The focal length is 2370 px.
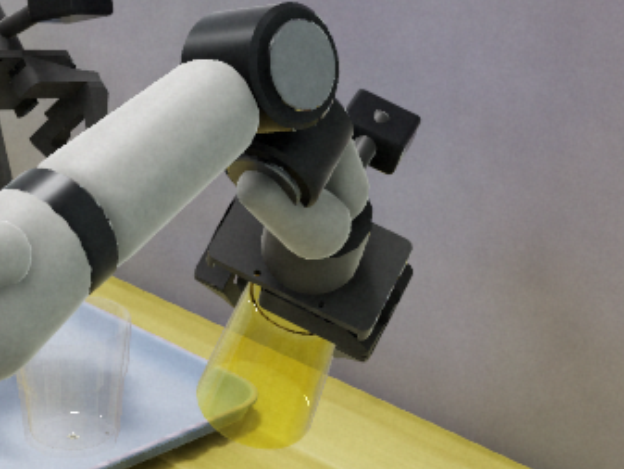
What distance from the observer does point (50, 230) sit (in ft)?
3.500

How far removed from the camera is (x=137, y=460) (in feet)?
5.188

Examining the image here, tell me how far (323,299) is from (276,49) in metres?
0.201

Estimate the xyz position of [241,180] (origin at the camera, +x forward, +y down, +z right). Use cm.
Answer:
(123.1, -2.8, -3.7)

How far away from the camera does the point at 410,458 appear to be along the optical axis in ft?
5.274

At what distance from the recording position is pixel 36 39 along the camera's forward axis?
6.123ft

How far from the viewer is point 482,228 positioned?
1.569 m

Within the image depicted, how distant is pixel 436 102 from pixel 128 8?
0.311 meters

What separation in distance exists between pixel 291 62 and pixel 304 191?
8.6 centimetres

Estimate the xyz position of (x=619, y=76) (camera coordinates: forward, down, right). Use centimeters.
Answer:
(144.7, -9.6, 18.8)

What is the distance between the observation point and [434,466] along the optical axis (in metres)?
1.599

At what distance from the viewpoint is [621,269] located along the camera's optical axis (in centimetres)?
149.1

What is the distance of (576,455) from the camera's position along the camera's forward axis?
1.565 meters

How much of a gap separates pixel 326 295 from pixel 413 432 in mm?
341

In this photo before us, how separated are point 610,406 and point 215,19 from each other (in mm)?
466

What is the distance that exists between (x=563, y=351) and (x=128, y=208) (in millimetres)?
520

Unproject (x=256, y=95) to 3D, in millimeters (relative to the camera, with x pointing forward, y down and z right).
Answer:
(1168, -68, -27)

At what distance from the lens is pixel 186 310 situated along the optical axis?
5.978ft
